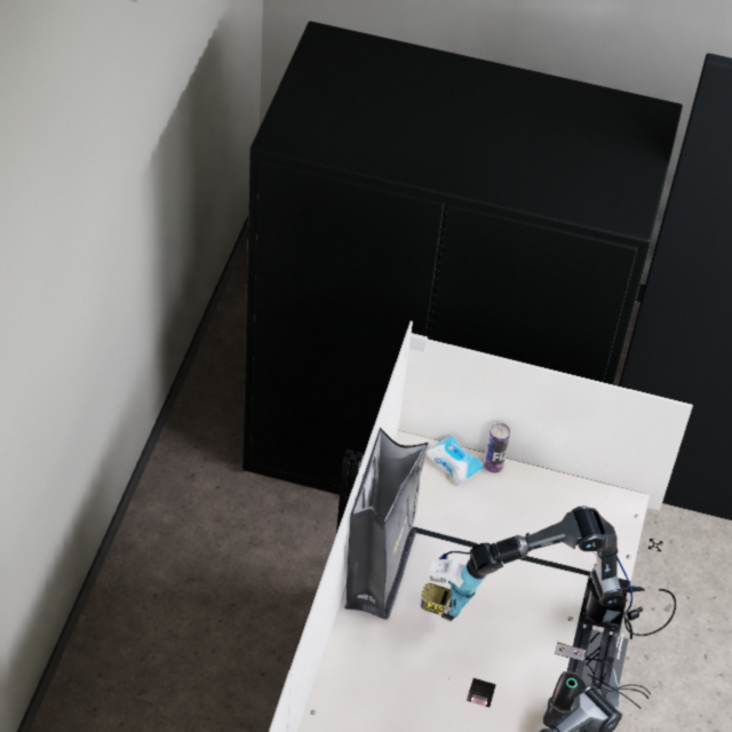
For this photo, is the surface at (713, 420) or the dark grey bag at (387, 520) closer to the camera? the dark grey bag at (387, 520)
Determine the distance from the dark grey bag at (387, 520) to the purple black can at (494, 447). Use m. 0.62 m
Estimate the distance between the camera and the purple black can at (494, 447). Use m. 4.92 m
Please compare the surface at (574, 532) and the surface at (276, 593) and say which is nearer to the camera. the surface at (574, 532)
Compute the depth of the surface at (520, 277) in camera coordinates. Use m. 4.96 m
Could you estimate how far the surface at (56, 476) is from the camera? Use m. 4.97 m
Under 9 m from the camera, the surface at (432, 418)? yes
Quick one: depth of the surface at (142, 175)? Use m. 5.09 m
